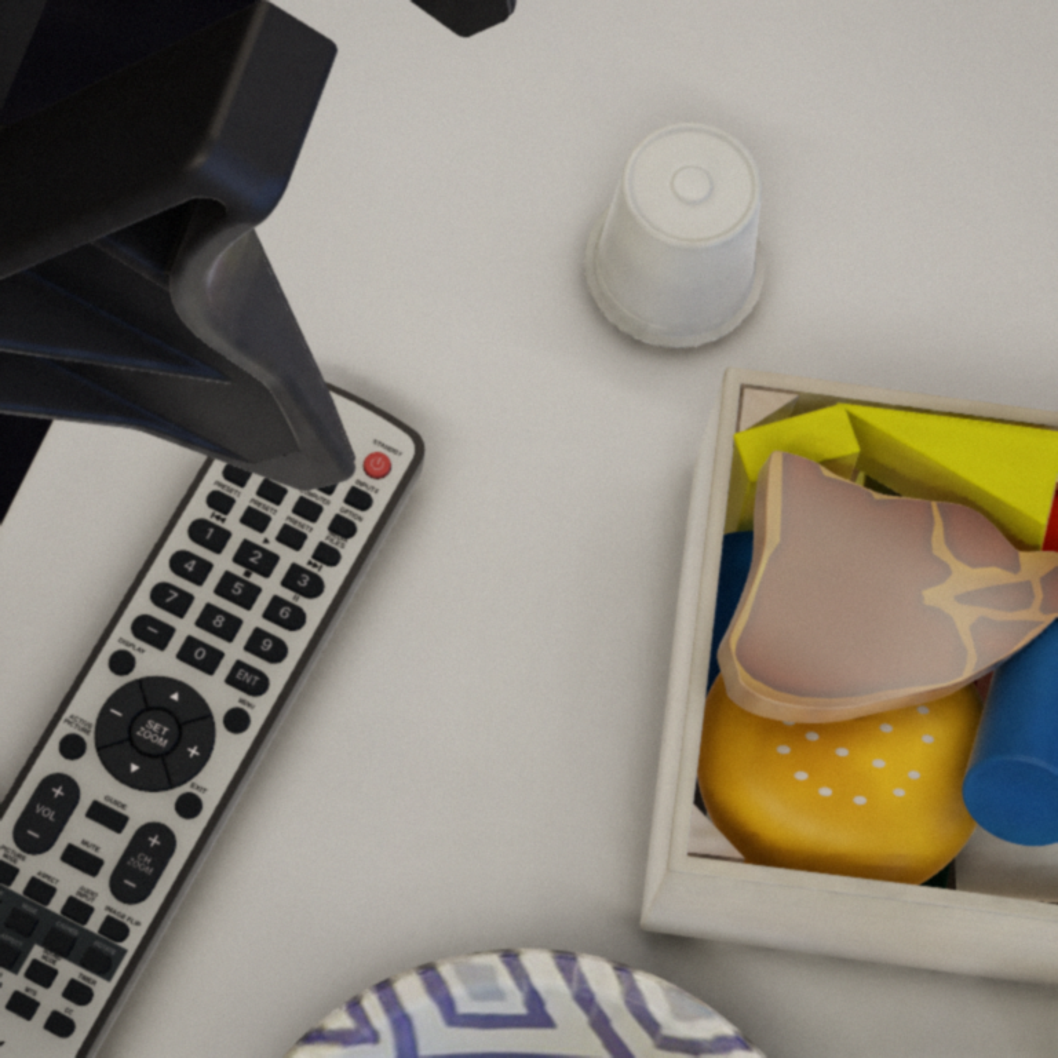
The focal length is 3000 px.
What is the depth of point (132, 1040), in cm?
74.0
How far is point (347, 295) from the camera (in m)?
0.82
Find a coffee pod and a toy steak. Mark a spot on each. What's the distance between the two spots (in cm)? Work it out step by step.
Coffee pod: pixel (703, 252), depth ≈ 77.9 cm
Toy steak: pixel (920, 613), depth ≈ 72.2 cm
Gap in the image plane ≈ 10.4 cm
Depth gap = 77.9 - 72.2 = 5.7 cm
Straight-line distance = √(gap in the image plane² + depth gap²) = √(10.4² + 5.7²) = 11.9 cm
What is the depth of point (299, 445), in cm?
39.2
